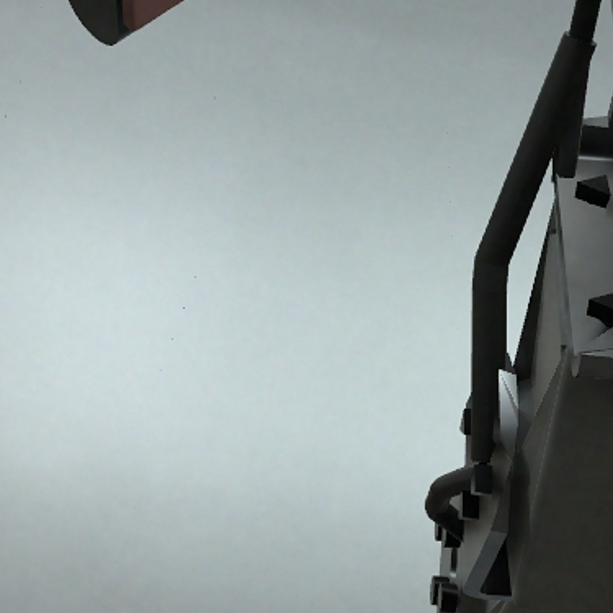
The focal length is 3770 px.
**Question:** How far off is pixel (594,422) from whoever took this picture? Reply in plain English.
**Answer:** Depth: 410mm.

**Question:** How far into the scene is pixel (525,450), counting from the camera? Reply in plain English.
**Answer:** That's 420mm.

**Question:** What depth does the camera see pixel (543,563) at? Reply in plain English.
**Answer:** It's roughly 425mm from the lens.

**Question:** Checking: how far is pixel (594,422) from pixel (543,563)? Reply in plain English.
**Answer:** ~23mm

